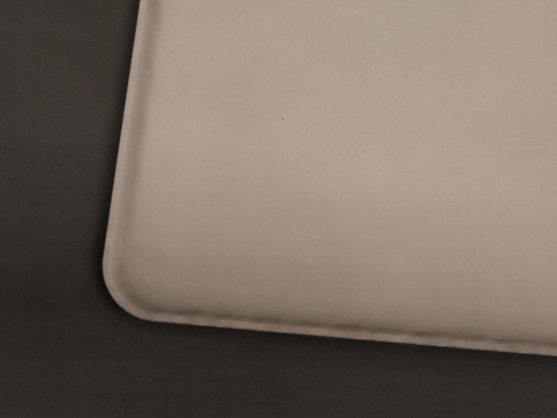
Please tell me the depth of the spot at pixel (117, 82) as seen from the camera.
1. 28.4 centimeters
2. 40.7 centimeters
2
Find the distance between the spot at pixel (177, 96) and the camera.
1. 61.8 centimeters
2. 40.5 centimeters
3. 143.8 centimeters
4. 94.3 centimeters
2
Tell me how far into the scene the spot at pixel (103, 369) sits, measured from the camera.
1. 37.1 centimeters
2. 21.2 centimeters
1
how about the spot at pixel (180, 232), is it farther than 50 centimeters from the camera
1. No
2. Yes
1
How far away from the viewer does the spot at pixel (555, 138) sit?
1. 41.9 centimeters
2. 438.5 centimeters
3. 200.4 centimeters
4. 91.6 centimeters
1
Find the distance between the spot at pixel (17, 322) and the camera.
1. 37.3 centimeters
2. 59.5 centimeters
1
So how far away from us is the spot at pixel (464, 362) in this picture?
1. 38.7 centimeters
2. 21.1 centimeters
1
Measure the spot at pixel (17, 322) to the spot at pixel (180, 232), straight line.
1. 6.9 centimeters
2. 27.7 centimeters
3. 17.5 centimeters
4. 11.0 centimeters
4
